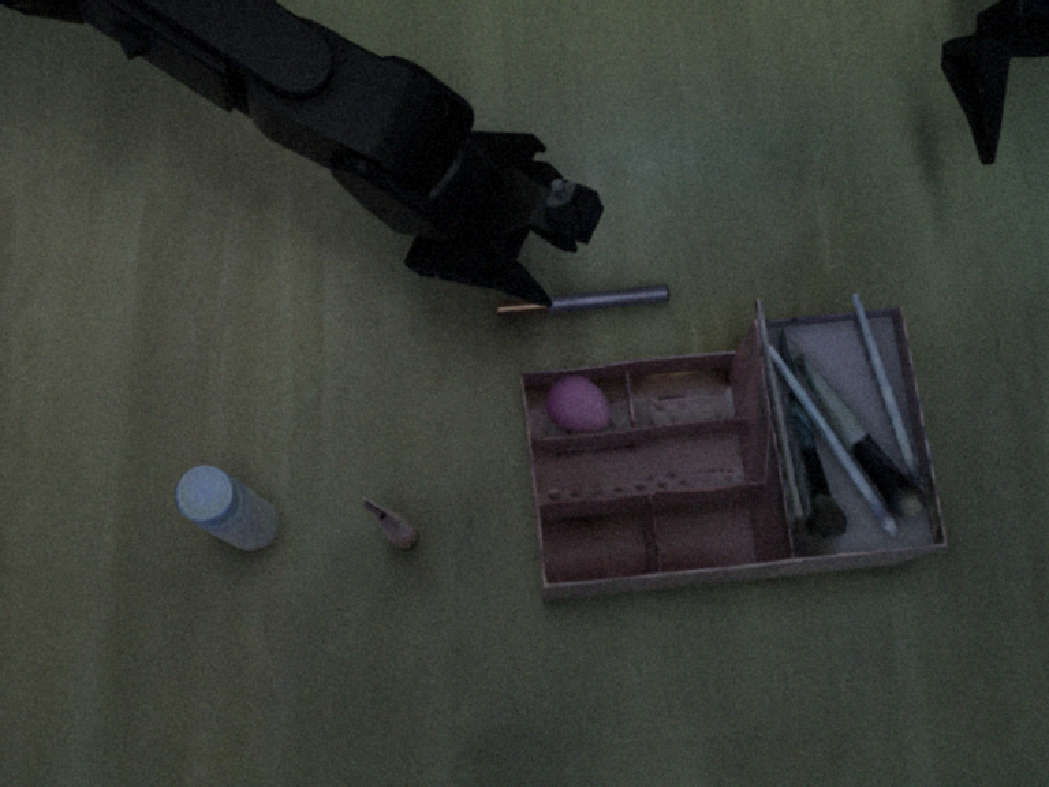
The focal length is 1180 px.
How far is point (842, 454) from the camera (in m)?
0.77
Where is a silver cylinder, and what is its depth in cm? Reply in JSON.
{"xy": [623, 294], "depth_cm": 90.2}
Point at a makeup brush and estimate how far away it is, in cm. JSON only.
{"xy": [884, 476], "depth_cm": 76.7}
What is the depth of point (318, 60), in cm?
64.7
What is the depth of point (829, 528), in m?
0.76
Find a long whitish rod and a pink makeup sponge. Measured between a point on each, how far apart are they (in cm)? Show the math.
Long whitish rod: at (884, 519), depth ≈ 77.0 cm
Pink makeup sponge: at (572, 395), depth ≈ 85.2 cm
Offset across the image ≈ 21.6 cm
Depth offset = 85.2 - 77.0 = 8.2 cm
Total distance = sqrt(offset across the image^2 + depth offset^2) = sqrt(21.6^2 + 8.2^2) = 23.1 cm
